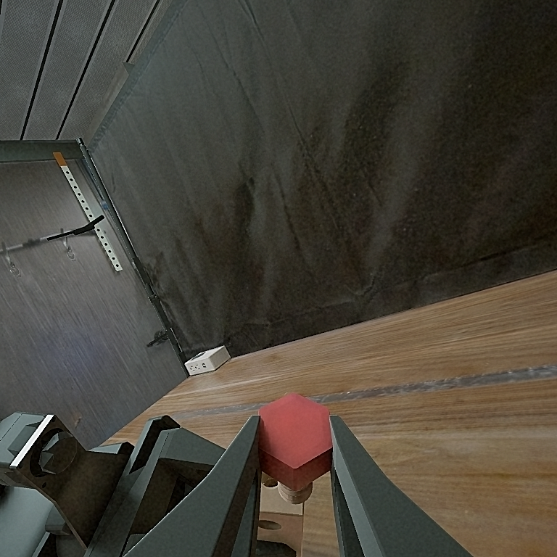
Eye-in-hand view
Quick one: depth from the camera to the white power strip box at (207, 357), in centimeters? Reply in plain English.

91.8 centimeters, roughly.

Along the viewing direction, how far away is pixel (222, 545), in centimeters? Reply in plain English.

Somewhere near 5.2 centimeters.

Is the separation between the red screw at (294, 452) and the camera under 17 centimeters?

yes

